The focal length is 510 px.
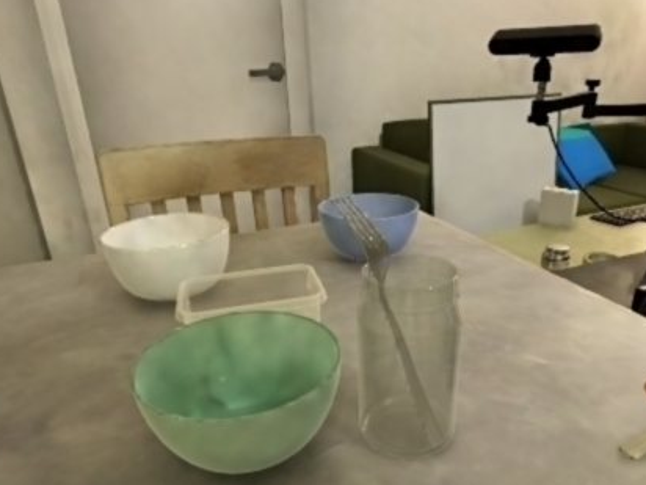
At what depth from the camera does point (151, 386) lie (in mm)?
381

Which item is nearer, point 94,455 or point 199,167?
point 94,455

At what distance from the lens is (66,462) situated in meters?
0.38

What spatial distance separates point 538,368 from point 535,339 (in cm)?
5.5

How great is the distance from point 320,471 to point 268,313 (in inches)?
5.50

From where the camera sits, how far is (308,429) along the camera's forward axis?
33.4 centimetres

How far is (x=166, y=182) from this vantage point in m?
0.97

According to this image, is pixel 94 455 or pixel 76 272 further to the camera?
pixel 76 272

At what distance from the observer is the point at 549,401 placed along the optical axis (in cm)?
41.7

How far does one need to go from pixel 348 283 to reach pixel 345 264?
0.229 ft

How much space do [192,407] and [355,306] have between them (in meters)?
0.26

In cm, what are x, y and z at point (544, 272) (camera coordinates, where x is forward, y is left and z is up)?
(68.1, -30.3, -4.1)

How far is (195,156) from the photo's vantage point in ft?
3.23

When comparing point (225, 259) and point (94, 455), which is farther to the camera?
point (225, 259)

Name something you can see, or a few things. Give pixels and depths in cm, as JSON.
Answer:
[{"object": "silver fork", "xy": [380, 253], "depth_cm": 36.7}, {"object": "mint green bowl", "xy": [265, 386], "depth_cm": 43.4}, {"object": "chair", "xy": [245, 167], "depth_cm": 101.3}, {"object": "white bowl", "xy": [157, 259], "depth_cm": 59.9}]

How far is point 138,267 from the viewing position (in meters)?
0.60

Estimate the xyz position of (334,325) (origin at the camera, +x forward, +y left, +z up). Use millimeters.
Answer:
(568, -14, -94)

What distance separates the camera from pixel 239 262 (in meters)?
0.77
